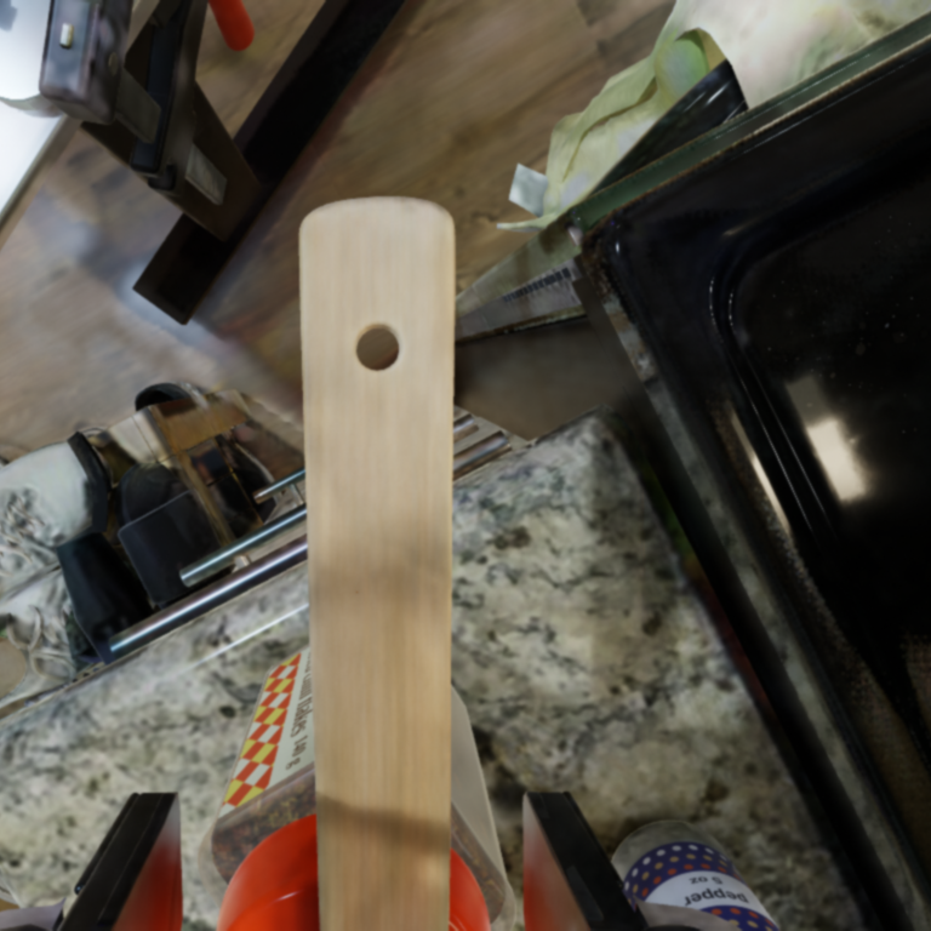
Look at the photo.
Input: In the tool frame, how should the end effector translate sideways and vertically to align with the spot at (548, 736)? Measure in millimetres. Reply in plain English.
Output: Move 70 millimeters to the right and 45 millimeters down.
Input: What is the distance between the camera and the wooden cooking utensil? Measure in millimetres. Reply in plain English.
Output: It's 133 millimeters away.
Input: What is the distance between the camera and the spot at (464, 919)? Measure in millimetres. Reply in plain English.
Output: It's 150 millimeters away.
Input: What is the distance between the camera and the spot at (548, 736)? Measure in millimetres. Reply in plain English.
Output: It's 298 millimeters away.
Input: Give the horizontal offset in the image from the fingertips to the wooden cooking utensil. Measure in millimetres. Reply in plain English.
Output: Close to 7 millimeters to the right.
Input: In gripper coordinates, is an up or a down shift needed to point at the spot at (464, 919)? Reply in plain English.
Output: Move the gripper down.
